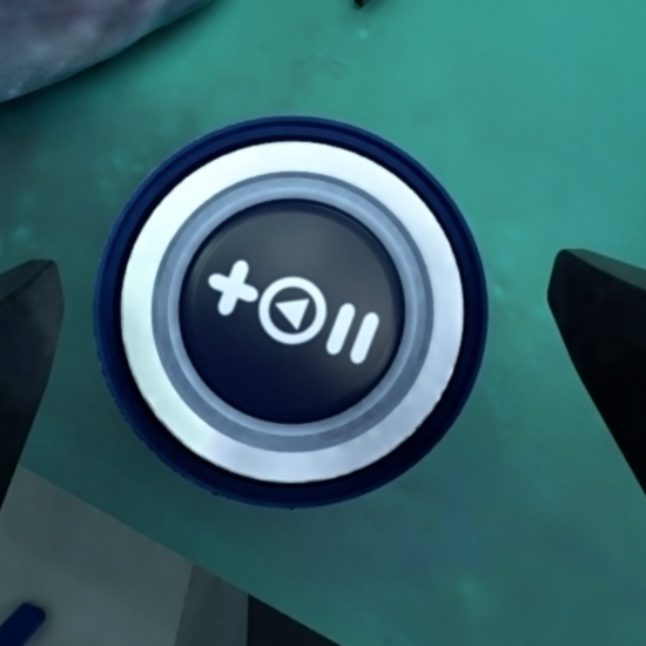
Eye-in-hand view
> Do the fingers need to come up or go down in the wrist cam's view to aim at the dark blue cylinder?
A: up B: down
B: down
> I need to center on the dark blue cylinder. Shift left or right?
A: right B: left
A: right
